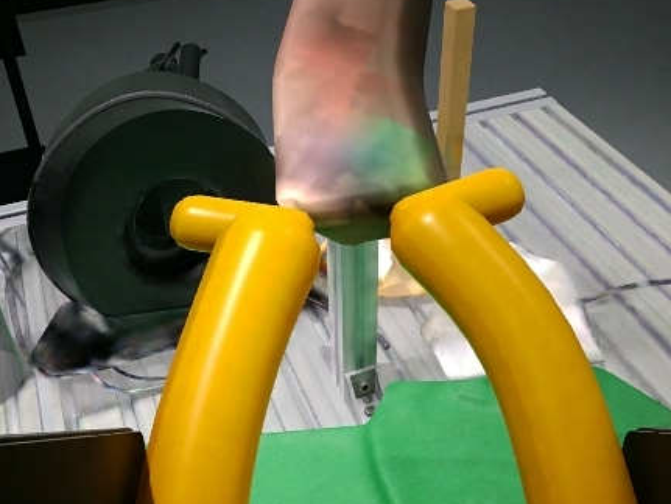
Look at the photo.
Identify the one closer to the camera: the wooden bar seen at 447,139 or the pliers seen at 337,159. The pliers sits closer.
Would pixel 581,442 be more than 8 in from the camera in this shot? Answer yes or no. no
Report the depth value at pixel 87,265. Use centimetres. That's 68.8 cm.
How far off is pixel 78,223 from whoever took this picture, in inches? Roughly 26.0 in from the viewpoint.
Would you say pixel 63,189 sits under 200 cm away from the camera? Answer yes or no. yes
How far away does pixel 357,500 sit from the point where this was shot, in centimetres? Approximately 58.7 cm.
